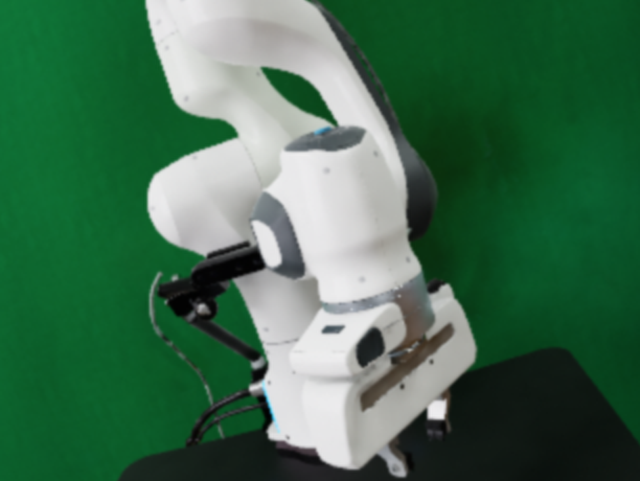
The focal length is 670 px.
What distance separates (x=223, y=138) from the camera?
1305 mm

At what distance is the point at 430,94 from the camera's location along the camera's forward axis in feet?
4.171

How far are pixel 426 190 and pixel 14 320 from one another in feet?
3.767

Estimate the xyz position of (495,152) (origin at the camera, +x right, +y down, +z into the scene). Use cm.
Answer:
(34.6, -17.5, 128.3)

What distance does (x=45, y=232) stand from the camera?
1.368 meters

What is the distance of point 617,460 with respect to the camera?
613 millimetres

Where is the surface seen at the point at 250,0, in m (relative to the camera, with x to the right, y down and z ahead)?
(-0.064, -0.217, 0.578)

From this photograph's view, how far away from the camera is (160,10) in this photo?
0.746 meters

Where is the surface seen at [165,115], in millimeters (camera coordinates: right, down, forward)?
(-308, -250, 1300)

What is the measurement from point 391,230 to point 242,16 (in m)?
0.240

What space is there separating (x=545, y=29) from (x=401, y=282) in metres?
0.926

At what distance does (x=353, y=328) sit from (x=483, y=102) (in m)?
0.882

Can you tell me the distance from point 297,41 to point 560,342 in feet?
3.323

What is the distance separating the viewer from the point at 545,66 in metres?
1.244

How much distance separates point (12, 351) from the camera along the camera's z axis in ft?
4.670

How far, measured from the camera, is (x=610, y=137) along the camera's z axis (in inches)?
49.35

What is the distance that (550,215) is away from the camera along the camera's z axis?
1.307m
